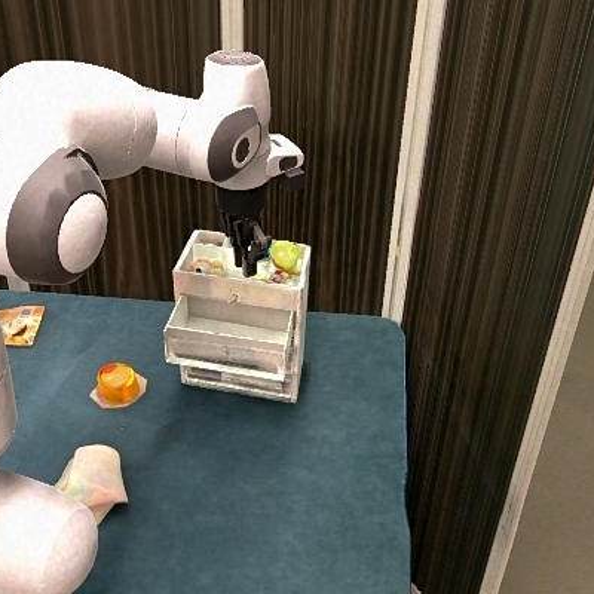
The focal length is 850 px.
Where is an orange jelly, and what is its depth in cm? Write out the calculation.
Location: (110, 386)
Edge pixels: (99, 404), (133, 370)
Size in pixels = sqrt((133 - 99)^2 + (404 - 370)^2) = 48 px
Physical size: about 8.3 cm
Distance from the camera = focal length * physical size / size in pixels = 850 * 8.3 / 48 = 147.0 cm
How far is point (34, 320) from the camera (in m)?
1.63
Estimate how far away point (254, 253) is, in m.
1.21
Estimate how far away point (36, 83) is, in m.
0.73
